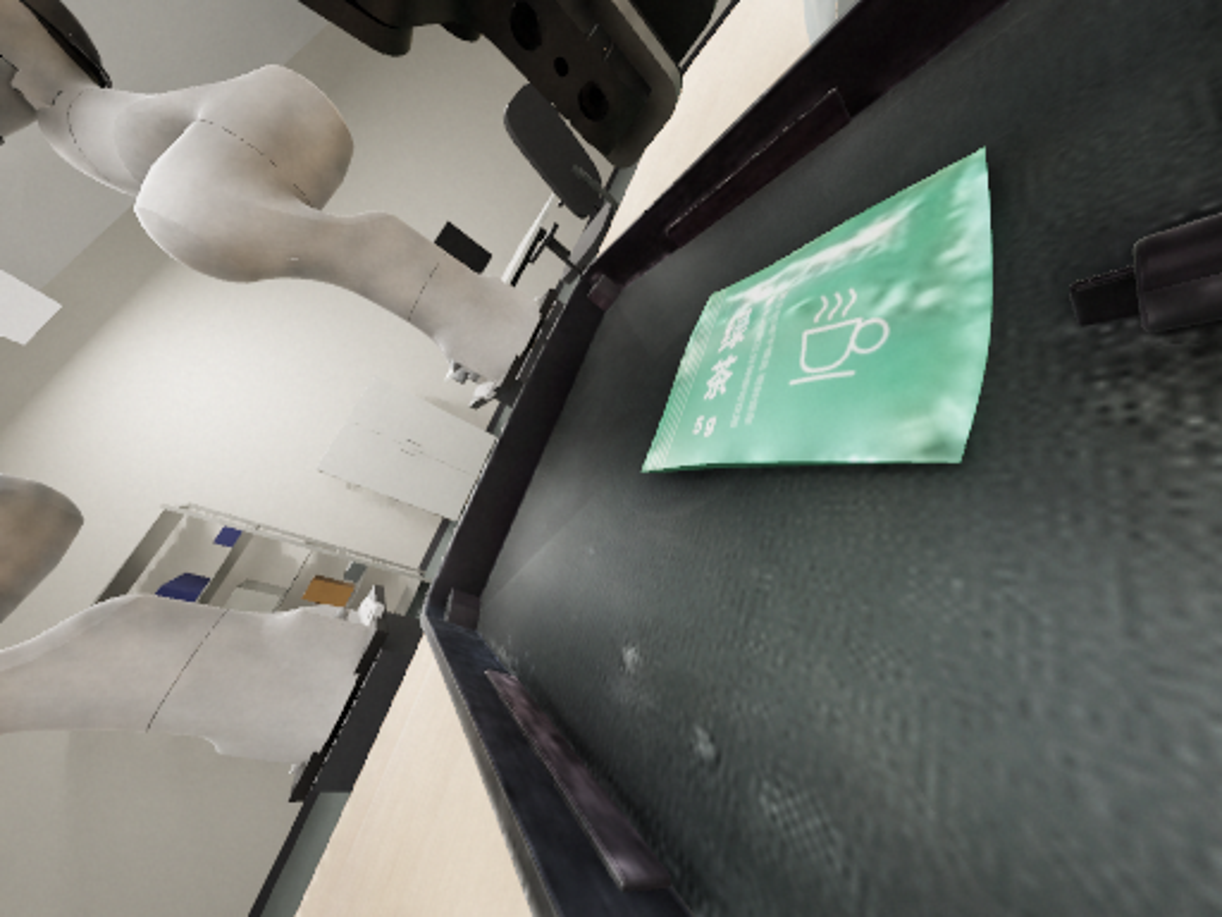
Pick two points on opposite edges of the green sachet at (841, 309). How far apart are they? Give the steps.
Actual size ~ 9.7 cm
Edge pixels: (701, 314), (992, 304)
Apparent size = sqrt((992 - 701)**2 + (314 - 304)**2) = 291 px
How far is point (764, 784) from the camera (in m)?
0.075
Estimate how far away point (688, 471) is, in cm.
13.9
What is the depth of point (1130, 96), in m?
0.079
